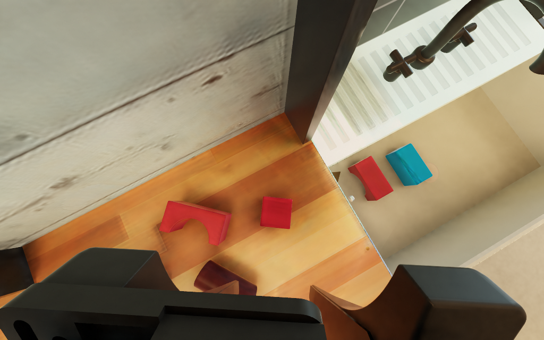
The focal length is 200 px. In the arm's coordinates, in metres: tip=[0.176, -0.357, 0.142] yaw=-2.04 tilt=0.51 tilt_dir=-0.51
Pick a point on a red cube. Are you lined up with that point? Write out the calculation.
Red cube: pixel (278, 213)
Where the gripper would land: (273, 260)
Error right in the image ~ 0.002 m
Error up in the image ~ 0.051 m
Image right, in the arm's axes = (cos(yaw), sin(yaw)) = (cos(-2.04), sin(-2.04)) = (-0.452, -0.892)
Image up, in the arm's axes = (-sin(yaw), cos(yaw)) = (0.892, -0.452)
Move = error right * image right + error up * image up = 0.002 * (-0.452, -0.892) + 0.051 * (0.892, -0.452) = (0.045, -0.025) m
Target = tip + move = (0.176, -0.357) + (0.045, -0.025) = (0.221, -0.382) m
Distance to move = sqrt(0.045**2 + (-0.025)**2) = 0.051 m
Lined up (within 0.02 m)? 0.051 >= 0.02, so no
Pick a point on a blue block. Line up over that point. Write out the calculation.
Blue block: pixel (404, 166)
Where the gripper would land: (273, 260)
Error right in the image ~ 0.189 m
Error up in the image ~ 0.121 m
Image right, in the arm's axes = (cos(yaw), sin(yaw)) = (cos(-2.04), sin(-2.04)) = (-0.452, -0.892)
Image up, in the arm's axes = (-sin(yaw), cos(yaw)) = (0.892, -0.452)
Move = error right * image right + error up * image up = 0.189 * (-0.452, -0.892) + 0.121 * (0.892, -0.452) = (0.023, -0.223) m
Target = tip + move = (0.176, -0.357) + (0.023, -0.223) = (0.199, -0.580) m
Distance to move = sqrt(0.023**2 + (-0.223)**2) = 0.224 m
Lined up to begin with (within 0.02 m)? 0.224 >= 0.02, so no
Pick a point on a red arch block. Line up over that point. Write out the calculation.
Red arch block: pixel (170, 220)
Where the gripper would land: (273, 260)
Error right in the image ~ -0.101 m
Error up in the image ~ 0.040 m
Image right, in the arm's axes = (cos(yaw), sin(yaw)) = (cos(-2.04), sin(-2.04)) = (-0.452, -0.892)
Image up, in the arm's axes = (-sin(yaw), cos(yaw)) = (0.892, -0.452)
Move = error right * image right + error up * image up = -0.101 * (-0.452, -0.892) + 0.040 * (0.892, -0.452) = (0.081, 0.072) m
Target = tip + move = (0.176, -0.357) + (0.081, 0.072) = (0.257, -0.285) m
Distance to move = sqrt(0.081**2 + 0.072**2) = 0.108 m
Lined up to begin with (within 0.02 m)? 0.108 >= 0.02, so no
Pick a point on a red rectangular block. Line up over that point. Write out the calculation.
Red rectangular block: pixel (376, 188)
Where the gripper would land: (273, 260)
Error right in the image ~ 0.147 m
Error up in the image ~ 0.087 m
Image right, in the arm's axes = (cos(yaw), sin(yaw)) = (cos(-2.04), sin(-2.04)) = (-0.452, -0.892)
Image up, in the arm's axes = (-sin(yaw), cos(yaw)) = (0.892, -0.452)
Move = error right * image right + error up * image up = 0.147 * (-0.452, -0.892) + 0.087 * (0.892, -0.452) = (0.011, -0.170) m
Target = tip + move = (0.176, -0.357) + (0.011, -0.170) = (0.187, -0.527) m
Distance to move = sqrt(0.011**2 + (-0.170)**2) = 0.170 m
Lined up to begin with (within 0.02 m)? 0.170 >= 0.02, so no
